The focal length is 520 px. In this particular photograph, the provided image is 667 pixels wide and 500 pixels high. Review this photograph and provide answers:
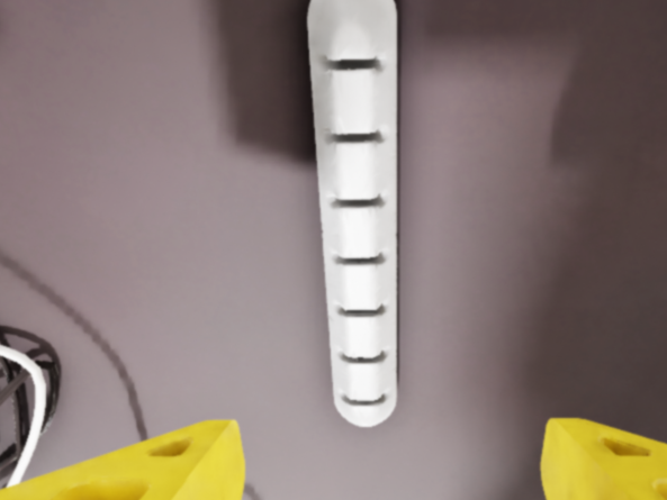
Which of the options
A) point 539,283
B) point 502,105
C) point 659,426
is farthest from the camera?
point 659,426

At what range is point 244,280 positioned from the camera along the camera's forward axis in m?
0.15

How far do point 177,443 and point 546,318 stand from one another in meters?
0.11

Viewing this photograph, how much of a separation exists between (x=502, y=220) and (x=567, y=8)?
5.1cm

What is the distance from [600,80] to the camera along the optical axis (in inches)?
4.56

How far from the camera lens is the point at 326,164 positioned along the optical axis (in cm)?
11.9

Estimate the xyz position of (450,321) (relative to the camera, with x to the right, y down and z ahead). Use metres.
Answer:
(0.034, 0.021, 0.150)

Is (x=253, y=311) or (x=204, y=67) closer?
(x=204, y=67)

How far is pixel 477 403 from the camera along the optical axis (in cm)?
16.4

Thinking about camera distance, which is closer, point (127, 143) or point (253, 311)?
point (127, 143)

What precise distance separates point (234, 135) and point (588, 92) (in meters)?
0.08

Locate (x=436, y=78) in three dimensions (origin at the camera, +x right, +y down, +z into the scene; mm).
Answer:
(24, -39, 118)

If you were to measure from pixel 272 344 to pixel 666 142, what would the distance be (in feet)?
0.38

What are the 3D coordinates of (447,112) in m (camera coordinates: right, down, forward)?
(0.027, -0.032, 0.122)

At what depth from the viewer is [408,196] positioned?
0.435 feet

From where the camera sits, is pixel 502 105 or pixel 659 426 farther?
pixel 659 426

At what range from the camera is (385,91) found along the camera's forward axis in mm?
110

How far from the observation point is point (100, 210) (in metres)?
0.14

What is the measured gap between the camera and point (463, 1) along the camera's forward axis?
0.11 meters

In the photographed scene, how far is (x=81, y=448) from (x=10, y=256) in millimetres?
76

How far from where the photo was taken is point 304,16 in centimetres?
11.4

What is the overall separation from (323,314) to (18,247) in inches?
3.43

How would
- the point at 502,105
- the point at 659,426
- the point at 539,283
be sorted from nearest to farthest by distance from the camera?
1. the point at 502,105
2. the point at 539,283
3. the point at 659,426
